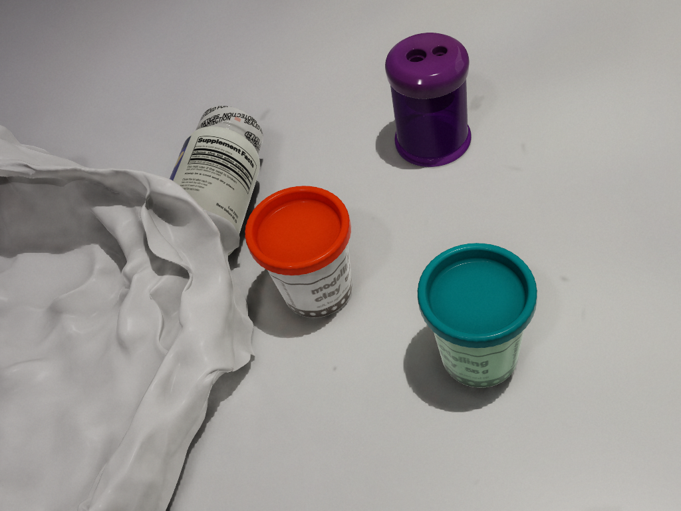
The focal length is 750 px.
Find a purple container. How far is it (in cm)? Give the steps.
Location: (445, 136)
Edges: (395, 127), (467, 121)
Apparent size = √((467 - 395)² + (127 - 121)²) = 72 px
Physical size ≈ 4.1 cm
Depth = focal length · physical size / apparent size = 750 · 4.1 / 72 = 42.7 cm
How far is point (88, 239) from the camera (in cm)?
42.5
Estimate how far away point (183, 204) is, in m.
0.370
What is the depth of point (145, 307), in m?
0.377
